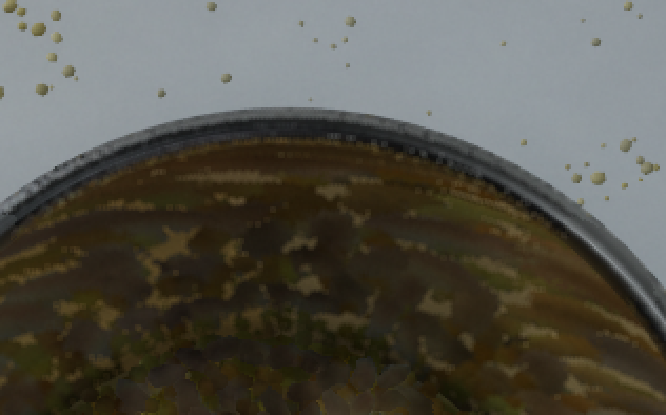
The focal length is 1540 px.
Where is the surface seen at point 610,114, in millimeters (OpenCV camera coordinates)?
(38, -13, 216)

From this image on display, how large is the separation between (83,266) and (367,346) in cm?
3.8

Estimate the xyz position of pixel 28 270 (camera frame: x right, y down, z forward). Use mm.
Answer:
(-25, 5, 126)

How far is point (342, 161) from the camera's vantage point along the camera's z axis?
12.7cm

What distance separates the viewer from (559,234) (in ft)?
0.40

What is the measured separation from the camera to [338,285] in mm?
149

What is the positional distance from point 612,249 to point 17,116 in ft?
0.38

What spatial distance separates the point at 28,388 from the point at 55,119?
0.08m

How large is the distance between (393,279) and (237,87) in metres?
0.08

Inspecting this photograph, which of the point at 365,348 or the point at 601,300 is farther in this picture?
the point at 365,348

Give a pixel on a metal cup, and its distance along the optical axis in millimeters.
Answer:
[551,336], 135 millimeters

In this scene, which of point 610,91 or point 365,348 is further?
point 610,91

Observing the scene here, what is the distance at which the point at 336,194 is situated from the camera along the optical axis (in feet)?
0.43

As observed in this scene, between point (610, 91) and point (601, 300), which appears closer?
point (601, 300)

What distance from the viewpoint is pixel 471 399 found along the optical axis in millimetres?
158

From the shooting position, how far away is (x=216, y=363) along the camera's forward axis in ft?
0.51

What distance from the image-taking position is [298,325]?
0.518 ft

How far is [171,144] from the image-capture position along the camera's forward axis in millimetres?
123
